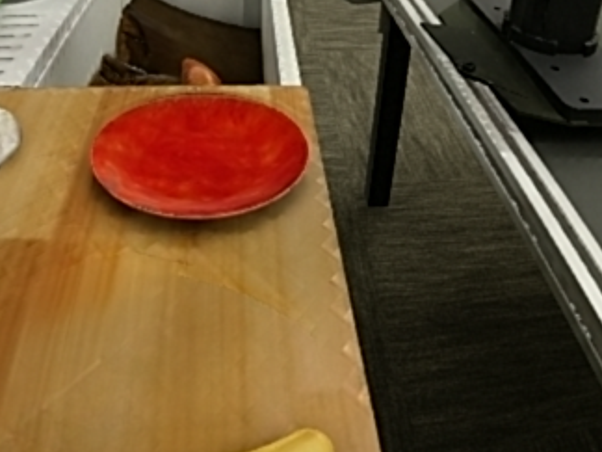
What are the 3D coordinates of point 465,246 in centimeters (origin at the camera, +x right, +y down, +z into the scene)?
(29.0, 4.1, 107.6)

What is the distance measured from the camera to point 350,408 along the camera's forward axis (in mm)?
185

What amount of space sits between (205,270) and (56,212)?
0.236ft

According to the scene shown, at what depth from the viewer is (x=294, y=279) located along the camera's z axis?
226 millimetres

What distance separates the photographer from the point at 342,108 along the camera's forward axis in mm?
1426

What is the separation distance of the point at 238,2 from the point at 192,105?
1.430ft

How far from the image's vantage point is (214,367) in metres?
0.194

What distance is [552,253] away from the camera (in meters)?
0.247

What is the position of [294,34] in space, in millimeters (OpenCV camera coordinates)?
(-21, -556, 1747)

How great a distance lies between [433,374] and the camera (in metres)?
0.866

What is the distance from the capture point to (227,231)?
244mm

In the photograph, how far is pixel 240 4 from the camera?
2.264ft
